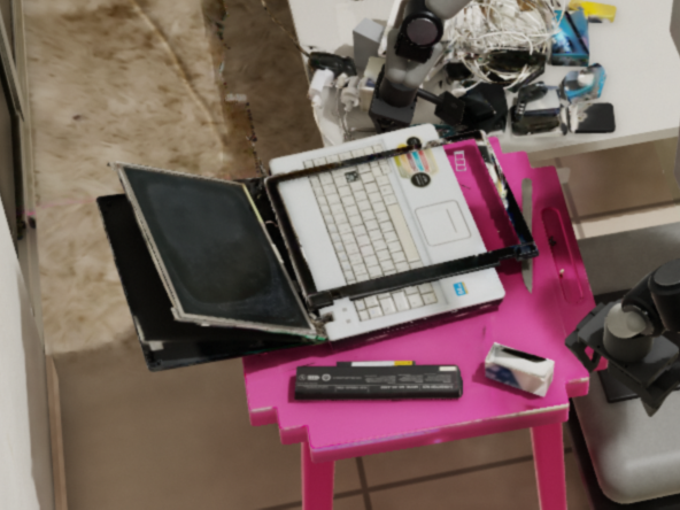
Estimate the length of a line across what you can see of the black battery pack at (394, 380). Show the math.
Physical size ≈ 22.0 cm
Edges: (295, 380), (462, 380)
Apparent size = 462 - 295 = 167 px
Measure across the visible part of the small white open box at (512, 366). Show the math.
Physical size ≈ 9.4 cm
Edges: (485, 358), (552, 380)
Apparent size = √((552 - 485)² + (380 - 358)²) = 71 px
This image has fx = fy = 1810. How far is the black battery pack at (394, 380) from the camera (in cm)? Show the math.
Distance = focal length × physical size / apparent size = 1810 × 22.0 / 167 = 238.4 cm
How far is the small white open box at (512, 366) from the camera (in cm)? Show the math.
Distance = focal length × physical size / apparent size = 1810 × 9.4 / 71 = 239.6 cm
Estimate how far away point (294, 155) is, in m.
2.61
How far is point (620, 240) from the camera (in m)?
2.93
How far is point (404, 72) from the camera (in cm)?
278.6
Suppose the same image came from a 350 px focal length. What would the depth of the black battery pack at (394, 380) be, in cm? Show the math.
Distance = focal length × physical size / apparent size = 350 × 22.0 / 167 = 46.1 cm
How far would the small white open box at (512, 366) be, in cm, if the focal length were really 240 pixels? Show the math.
Distance = focal length × physical size / apparent size = 240 × 9.4 / 71 = 31.8 cm
